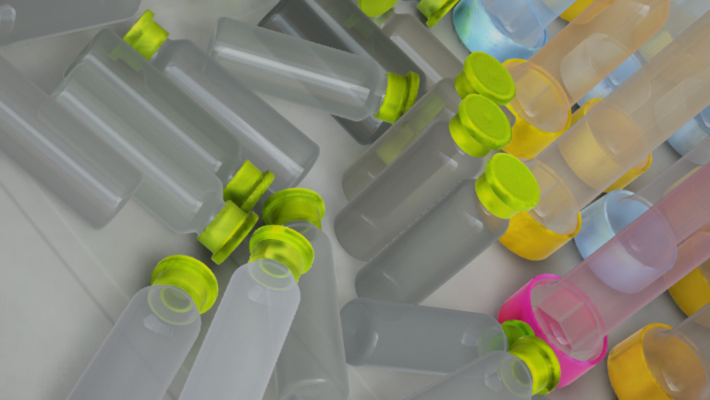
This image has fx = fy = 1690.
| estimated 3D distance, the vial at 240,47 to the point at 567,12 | 20.0 centimetres |
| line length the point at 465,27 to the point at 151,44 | 15.9 centimetres |
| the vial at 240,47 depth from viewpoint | 48.9 centimetres |
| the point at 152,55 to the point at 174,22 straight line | 3.8 centimetres |
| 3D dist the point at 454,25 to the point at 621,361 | 14.0 centimetres |
